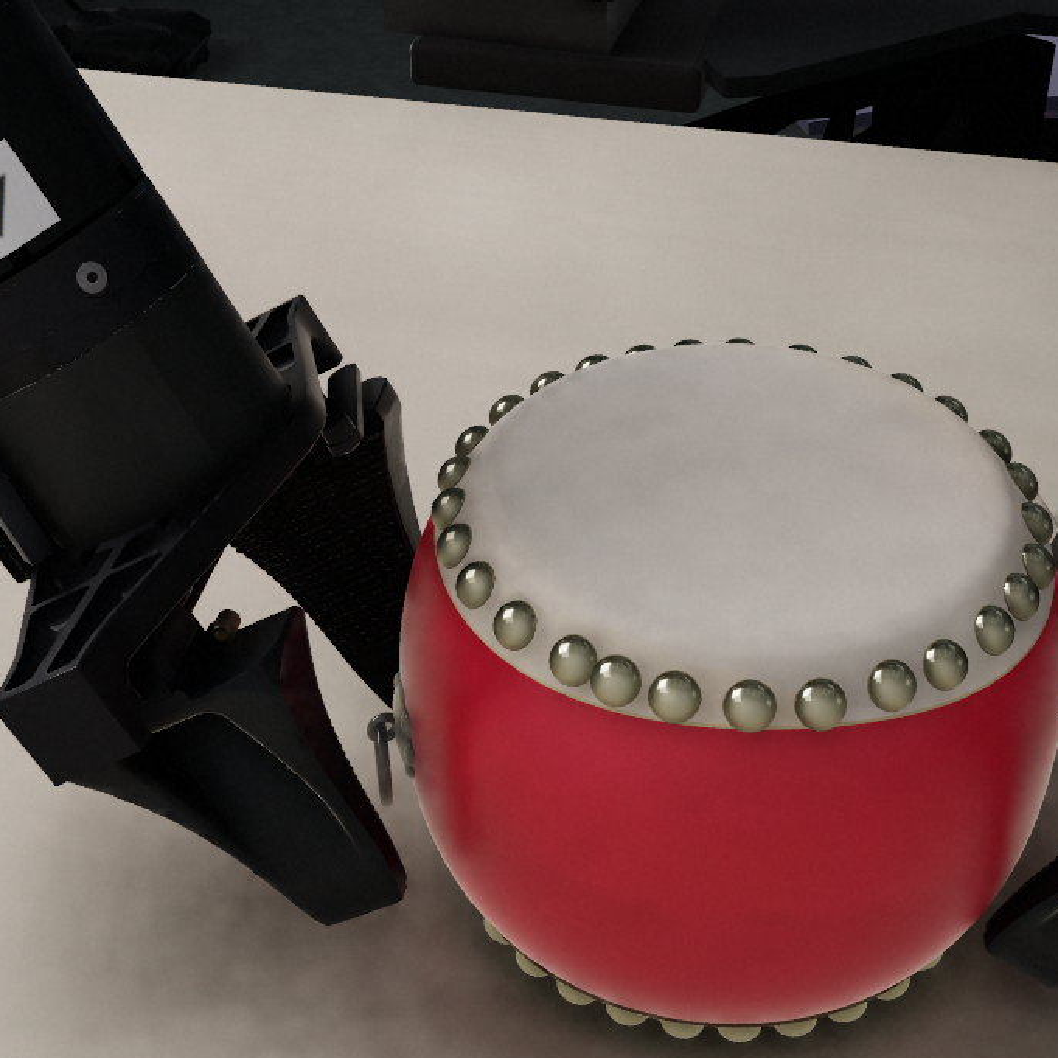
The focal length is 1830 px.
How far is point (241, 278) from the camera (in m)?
0.637
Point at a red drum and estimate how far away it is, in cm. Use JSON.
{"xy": [763, 612], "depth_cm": 32.8}
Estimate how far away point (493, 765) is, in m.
0.345
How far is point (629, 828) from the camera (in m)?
0.332
